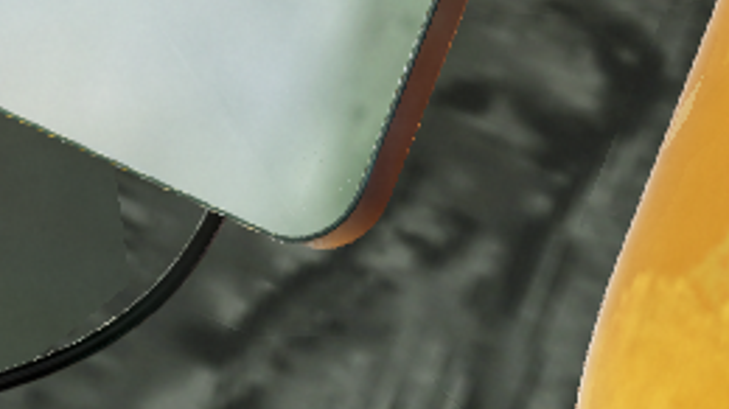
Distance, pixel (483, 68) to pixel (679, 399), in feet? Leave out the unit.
1.6
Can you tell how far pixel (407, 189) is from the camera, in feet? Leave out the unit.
7.9
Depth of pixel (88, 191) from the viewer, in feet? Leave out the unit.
8.1
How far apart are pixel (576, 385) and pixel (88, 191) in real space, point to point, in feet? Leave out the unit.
0.7
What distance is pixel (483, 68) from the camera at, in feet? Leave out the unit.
7.9
